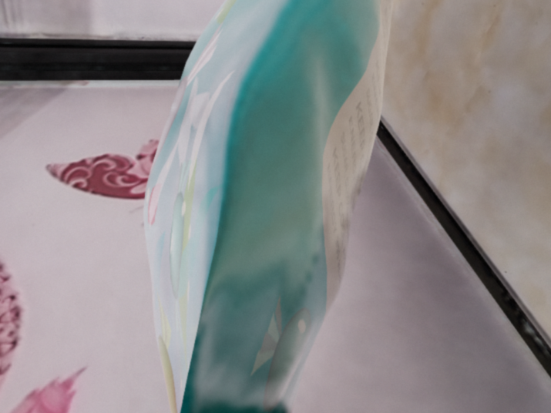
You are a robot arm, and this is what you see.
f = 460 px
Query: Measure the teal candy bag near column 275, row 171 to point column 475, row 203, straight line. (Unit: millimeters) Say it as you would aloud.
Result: two hundred seventy-two millimetres
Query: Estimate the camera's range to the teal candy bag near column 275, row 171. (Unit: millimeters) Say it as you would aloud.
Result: forty-three millimetres
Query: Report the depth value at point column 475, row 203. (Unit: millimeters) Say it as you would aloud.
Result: two hundred eighty-nine millimetres
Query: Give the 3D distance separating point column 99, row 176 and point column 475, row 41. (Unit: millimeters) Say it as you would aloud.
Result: two hundred eighty-five millimetres
